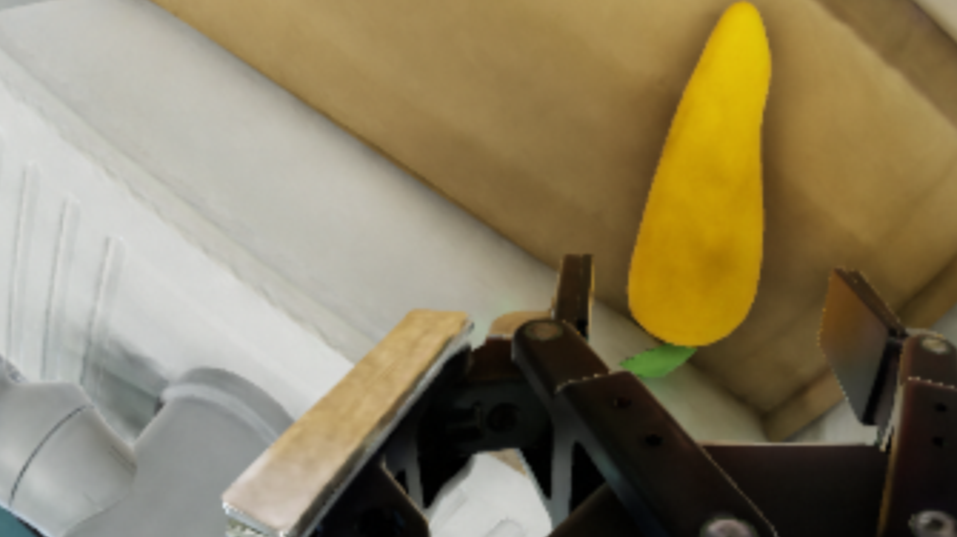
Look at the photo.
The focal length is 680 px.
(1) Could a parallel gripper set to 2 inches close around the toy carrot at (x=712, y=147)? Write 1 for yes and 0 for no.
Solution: 1
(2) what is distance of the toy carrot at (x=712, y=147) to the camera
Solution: 7.1 inches
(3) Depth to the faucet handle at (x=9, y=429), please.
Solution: 4.5 inches
